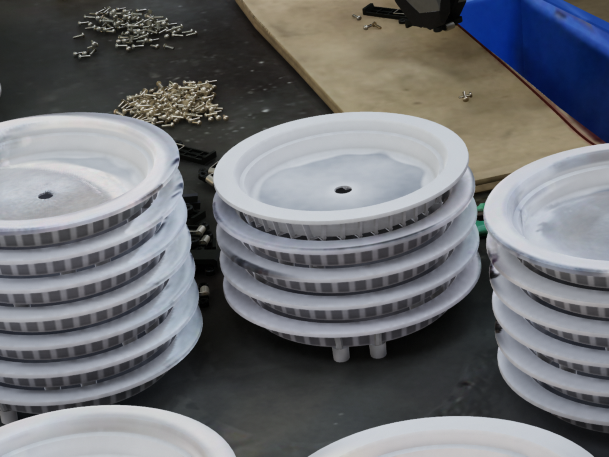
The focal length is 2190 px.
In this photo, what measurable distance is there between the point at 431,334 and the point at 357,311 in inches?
2.61

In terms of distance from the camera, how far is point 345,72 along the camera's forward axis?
1.861 meters

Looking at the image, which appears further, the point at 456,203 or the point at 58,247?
the point at 456,203

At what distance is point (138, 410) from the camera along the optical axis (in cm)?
123.6

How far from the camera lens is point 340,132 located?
5.006 feet

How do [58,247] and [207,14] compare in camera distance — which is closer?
[58,247]

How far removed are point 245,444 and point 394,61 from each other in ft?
1.928

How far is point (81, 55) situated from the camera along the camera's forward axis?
6.497 ft

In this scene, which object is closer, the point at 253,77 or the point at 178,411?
the point at 178,411

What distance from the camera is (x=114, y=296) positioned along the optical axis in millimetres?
1364

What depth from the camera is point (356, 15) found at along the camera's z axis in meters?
1.970

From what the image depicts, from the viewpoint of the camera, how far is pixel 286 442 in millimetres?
1364

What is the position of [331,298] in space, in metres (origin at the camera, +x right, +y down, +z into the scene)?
(0.017, 0.045, 1.419)

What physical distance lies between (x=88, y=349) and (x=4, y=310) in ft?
0.198

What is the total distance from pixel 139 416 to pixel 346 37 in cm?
76.6

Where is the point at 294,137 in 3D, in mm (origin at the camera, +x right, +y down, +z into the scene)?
(-7, -63, 1521)

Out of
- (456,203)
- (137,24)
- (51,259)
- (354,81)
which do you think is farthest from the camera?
(137,24)

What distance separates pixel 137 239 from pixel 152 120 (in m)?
0.451

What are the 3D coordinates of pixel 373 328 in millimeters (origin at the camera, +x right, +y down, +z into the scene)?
(45, 65, 1420)

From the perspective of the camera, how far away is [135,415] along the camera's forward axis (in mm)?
1231

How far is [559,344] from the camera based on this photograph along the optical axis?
1.300 meters

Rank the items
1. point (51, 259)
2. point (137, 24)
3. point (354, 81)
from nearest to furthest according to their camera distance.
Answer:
point (51, 259) < point (354, 81) < point (137, 24)

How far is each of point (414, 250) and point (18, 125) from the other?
27.8 cm
